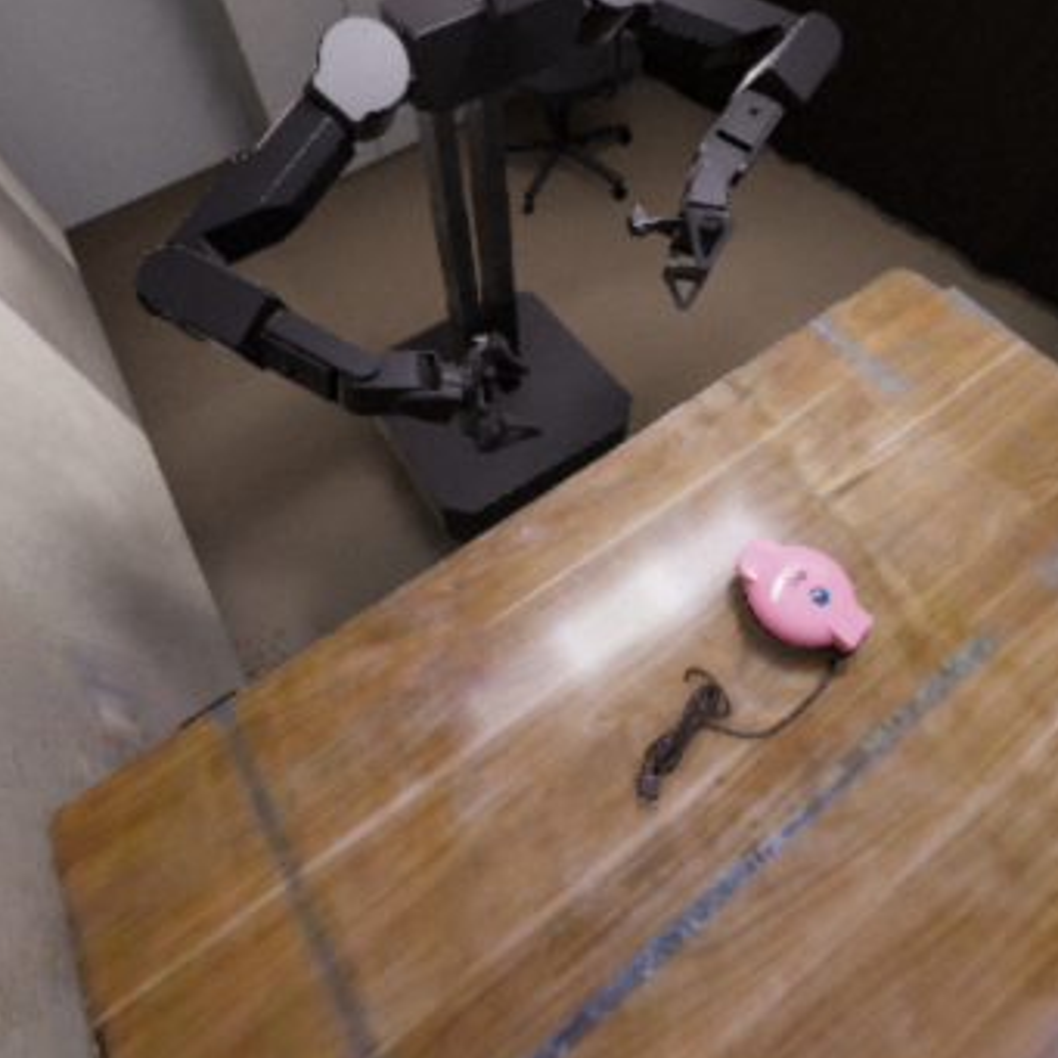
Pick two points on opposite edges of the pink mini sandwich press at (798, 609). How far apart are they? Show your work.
Actual span ≈ 12.2 cm
Endpoints: (788, 648), (815, 549)
Span in pixels = √((815 - 788)² + (648 - 549)²) = 103 px
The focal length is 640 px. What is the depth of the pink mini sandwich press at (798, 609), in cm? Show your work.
Distance from the camera = focal length · actual span / span in pixels = 640 · 12.2 / 103 = 75.8 cm
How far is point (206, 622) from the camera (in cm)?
163.8
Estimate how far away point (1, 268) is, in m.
1.713
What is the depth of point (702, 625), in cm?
80.1
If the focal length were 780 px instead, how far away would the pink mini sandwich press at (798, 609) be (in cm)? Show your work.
Distance from the camera = focal length · actual span / span in pixels = 780 · 12.2 / 103 = 92.4 cm
